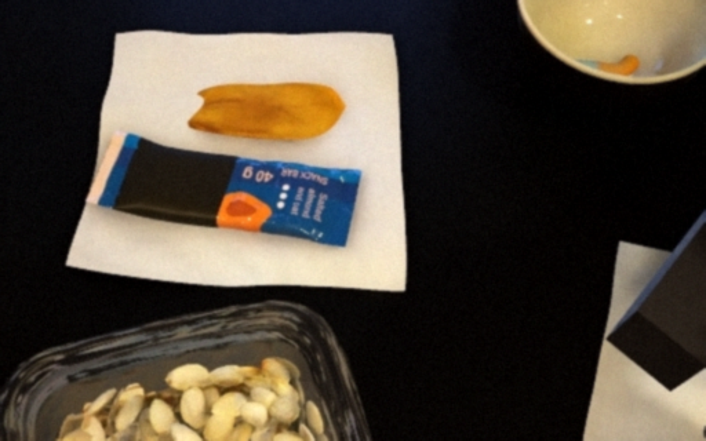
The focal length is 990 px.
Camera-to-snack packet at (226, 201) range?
roughly 20.1 in
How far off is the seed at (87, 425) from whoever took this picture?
roughly 16.3 in
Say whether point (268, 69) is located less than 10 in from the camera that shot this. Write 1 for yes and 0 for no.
0
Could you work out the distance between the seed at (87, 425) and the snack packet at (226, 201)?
roughly 5.7 in
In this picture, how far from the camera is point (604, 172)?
roughly 21.6 in
